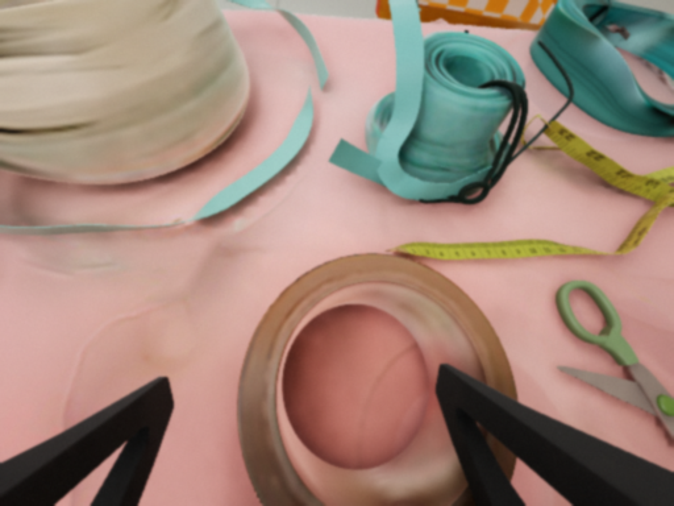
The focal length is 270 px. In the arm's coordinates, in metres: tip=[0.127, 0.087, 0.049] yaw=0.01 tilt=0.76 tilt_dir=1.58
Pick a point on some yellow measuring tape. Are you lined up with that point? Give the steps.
Yellow measuring tape: pixel (524, 248)
Going straight down, the gripper lands at: (310, 381)
Gap right in the picture ≈ 0.143 m
Gap up in the picture ≈ 0.075 m
Picture right, in the arm's axes = (cos(yaw), sin(yaw)) = (cos(0.01), sin(0.01)) = (1.000, 0.010)
Picture up, in the arm's axes = (-sin(yaw), cos(yaw)) = (-0.010, 1.000)
Move = gap right × picture right + gap up × picture up = 0.143 × (1.000, 0.010) + 0.075 × (-0.010, 1.000) = (0.142, 0.076) m
Goal = tip + move = (0.127, 0.087) + (0.142, 0.076) = (0.269, 0.163) m
Length of the move = √(0.142² + 0.076²) = 0.161 m
Lined up (within 0.02 m)? 0.161 ≥ 0.02, so no
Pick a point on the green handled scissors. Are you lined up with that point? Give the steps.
Green handled scissors: pixel (648, 394)
Going straight down, the gripper lands at: (310, 381)
Gap right in the picture ≈ 0.181 m
Gap up in the picture ≈ -0.015 m
Picture right, in the arm's axes = (cos(yaw), sin(yaw)) = (cos(0.01), sin(0.01)) = (1.000, 0.010)
Picture up, in the arm's axes = (-sin(yaw), cos(yaw)) = (-0.010, 1.000)
Move = gap right × picture right + gap up × picture up = 0.181 × (1.000, 0.010) + (-0.015) × (-0.010, 1.000) = (0.181, -0.013) m
Goal = tip + move = (0.127, 0.087) + (0.181, -0.013) = (0.308, 0.074) m
Length of the move = √(0.181² + (-0.013)²) = 0.181 m
Lined up (within 0.02 m)? 0.181 ≥ 0.02, so no
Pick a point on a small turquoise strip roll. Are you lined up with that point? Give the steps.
Small turquoise strip roll: pixel (465, 131)
Going straight down, the gripper lands at: (310, 381)
Gap right in the picture ≈ 0.095 m
Gap up in the picture ≈ 0.136 m
Picture right, in the arm's axes = (cos(yaw), sin(yaw)) = (cos(0.01), sin(0.01)) = (1.000, 0.010)
Picture up, in the arm's axes = (-sin(yaw), cos(yaw)) = (-0.010, 1.000)
Move = gap right × picture right + gap up × picture up = 0.095 × (1.000, 0.010) + 0.136 × (-0.010, 1.000) = (0.094, 0.137) m
Goal = tip + move = (0.127, 0.087) + (0.094, 0.137) = (0.221, 0.224) m
Length of the move = √(0.094² + 0.137²) = 0.166 m
Lined up (within 0.02 m)? 0.166 ≥ 0.02, so no
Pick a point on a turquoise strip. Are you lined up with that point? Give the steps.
Turquoise strip: pixel (404, 74)
Going straight down, the gripper lands at: (310, 381)
Gap right in the picture ≈ 0.055 m
Gap up in the picture ≈ 0.158 m
Picture right, in the arm's axes = (cos(yaw), sin(yaw)) = (cos(0.01), sin(0.01)) = (1.000, 0.010)
Picture up, in the arm's axes = (-sin(yaw), cos(yaw)) = (-0.010, 1.000)
Move = gap right × picture right + gap up × picture up = 0.055 × (1.000, 0.010) + 0.158 × (-0.010, 1.000) = (0.053, 0.159) m
Goal = tip + move = (0.127, 0.087) + (0.053, 0.159) = (0.180, 0.246) m
Length of the move = √(0.053² + 0.159²) = 0.168 m
Lined up (within 0.02 m)? 0.168 ≥ 0.02, so no
